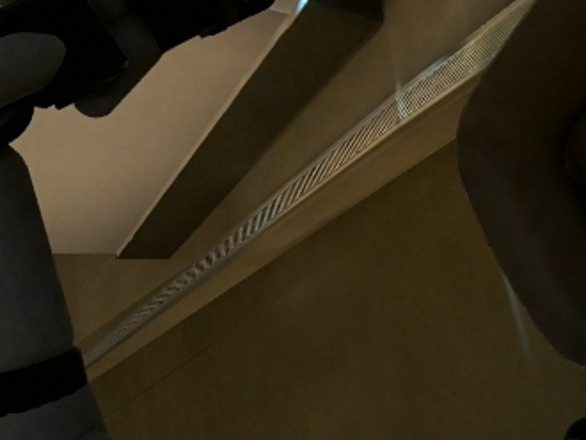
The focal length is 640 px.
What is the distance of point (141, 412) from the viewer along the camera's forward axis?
1.860 m

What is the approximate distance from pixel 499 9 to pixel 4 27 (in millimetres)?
404

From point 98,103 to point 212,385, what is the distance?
109.2cm

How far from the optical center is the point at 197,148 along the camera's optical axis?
978 mm

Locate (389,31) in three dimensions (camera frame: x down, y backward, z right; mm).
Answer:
(-218, -735, 114)

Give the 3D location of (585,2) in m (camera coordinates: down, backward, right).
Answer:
(-0.122, -0.334, 0.162)

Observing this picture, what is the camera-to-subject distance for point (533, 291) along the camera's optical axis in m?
0.334

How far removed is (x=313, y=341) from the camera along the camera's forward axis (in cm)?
104.4

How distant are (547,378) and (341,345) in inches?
15.72

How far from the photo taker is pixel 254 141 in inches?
38.45

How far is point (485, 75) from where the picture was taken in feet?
1.195

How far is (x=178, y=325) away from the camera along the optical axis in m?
1.618

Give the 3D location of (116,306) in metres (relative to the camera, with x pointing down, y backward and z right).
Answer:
(0.219, -1.763, -0.427)

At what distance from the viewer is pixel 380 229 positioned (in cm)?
88.8

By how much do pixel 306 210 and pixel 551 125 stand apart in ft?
1.867

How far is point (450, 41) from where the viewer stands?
63.9 centimetres
